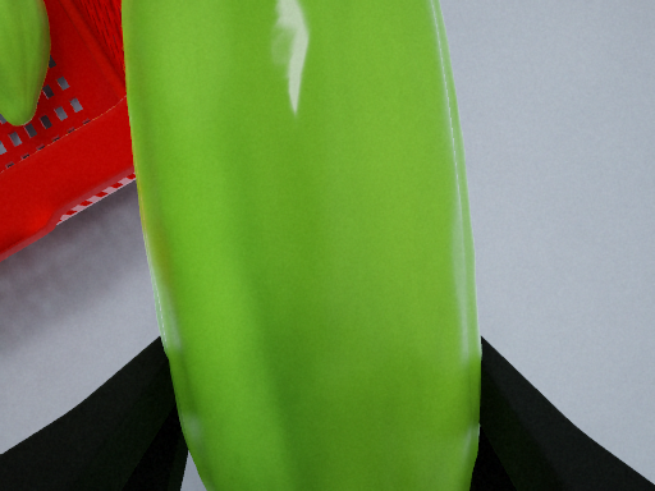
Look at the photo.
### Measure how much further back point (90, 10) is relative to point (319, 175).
Around 0.170 m.

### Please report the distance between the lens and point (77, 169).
Around 0.149 m.

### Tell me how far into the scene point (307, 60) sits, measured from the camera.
Around 0.069 m.

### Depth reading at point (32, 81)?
Around 0.229 m.

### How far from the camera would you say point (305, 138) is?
Around 0.070 m.

